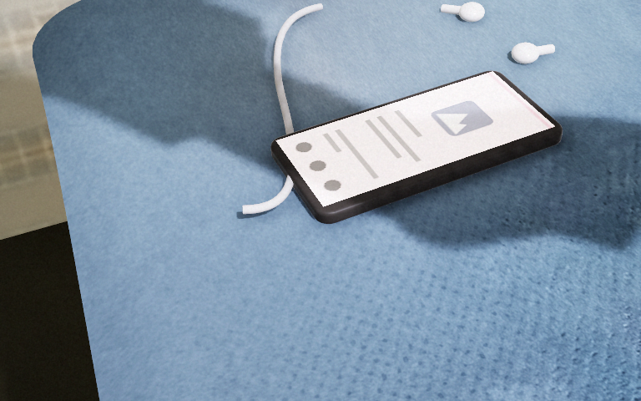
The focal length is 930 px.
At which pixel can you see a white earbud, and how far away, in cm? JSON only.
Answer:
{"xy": [527, 55], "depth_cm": 60.7}

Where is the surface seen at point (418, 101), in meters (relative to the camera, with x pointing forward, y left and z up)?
(0.575, -0.060, 0.061)

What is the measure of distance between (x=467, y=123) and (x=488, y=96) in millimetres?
31

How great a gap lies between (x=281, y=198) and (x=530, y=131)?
0.500 ft

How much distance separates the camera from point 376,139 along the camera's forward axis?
548mm

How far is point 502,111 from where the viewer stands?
1.844 feet

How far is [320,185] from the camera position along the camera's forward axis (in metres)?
0.519

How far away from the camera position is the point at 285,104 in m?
0.587

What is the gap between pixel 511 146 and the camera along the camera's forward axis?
1.759ft

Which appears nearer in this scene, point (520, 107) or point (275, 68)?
point (520, 107)

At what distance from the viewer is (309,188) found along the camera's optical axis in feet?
1.699

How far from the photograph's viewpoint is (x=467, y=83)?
58.7 cm

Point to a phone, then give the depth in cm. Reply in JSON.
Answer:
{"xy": [325, 157], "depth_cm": 53.8}

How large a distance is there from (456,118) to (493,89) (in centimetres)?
3.8

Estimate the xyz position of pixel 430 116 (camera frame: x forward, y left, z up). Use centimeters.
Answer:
(56.2, -6.6, 5.0)

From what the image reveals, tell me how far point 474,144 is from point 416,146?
0.034 meters

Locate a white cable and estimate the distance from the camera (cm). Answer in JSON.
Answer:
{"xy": [286, 119], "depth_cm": 57.5}

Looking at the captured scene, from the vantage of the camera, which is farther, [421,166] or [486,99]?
[486,99]

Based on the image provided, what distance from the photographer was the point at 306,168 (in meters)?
0.531

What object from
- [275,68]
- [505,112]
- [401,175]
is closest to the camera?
[401,175]
